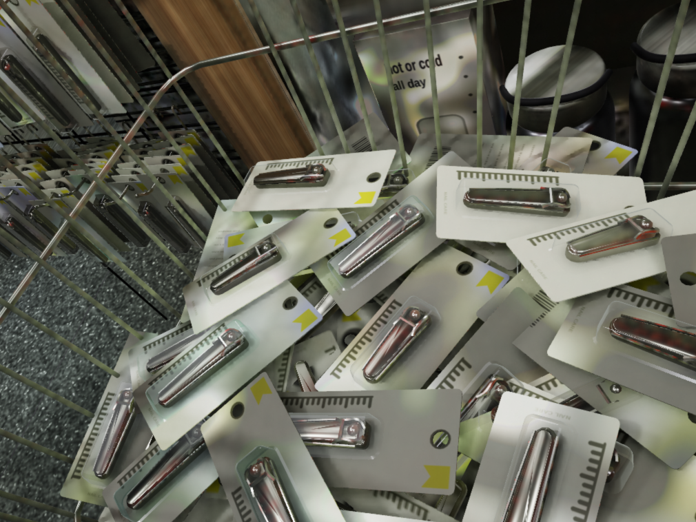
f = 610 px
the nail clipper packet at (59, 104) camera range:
54 centimeters
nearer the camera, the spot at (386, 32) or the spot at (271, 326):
the spot at (271, 326)
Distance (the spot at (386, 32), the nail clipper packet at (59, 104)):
30 centimeters
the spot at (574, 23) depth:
32 centimeters
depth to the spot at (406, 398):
32 centimeters
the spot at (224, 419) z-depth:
35 centimeters
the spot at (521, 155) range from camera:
42 centimeters
